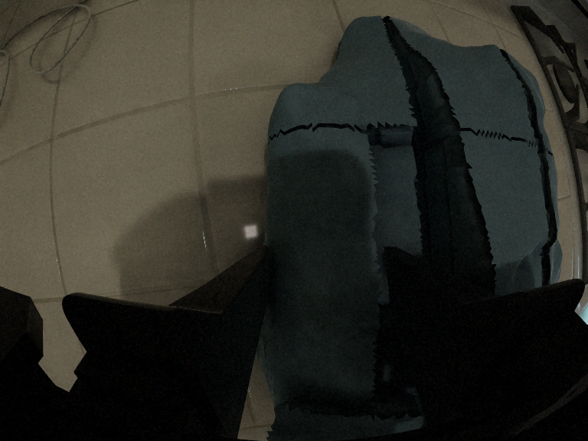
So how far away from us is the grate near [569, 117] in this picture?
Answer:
The grate near [569, 117] sits 21.9 centimetres from the camera.
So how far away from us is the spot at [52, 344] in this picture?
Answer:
The spot at [52, 344] sits 12.3 centimetres from the camera.
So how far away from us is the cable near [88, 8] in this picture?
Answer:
The cable near [88, 8] sits 12.0 centimetres from the camera.
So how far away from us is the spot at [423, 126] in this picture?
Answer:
The spot at [423, 126] sits 11.2 centimetres from the camera.
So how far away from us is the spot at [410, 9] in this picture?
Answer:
The spot at [410, 9] sits 17.6 centimetres from the camera.
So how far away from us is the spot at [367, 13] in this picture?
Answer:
The spot at [367, 13] sits 16.7 centimetres from the camera.
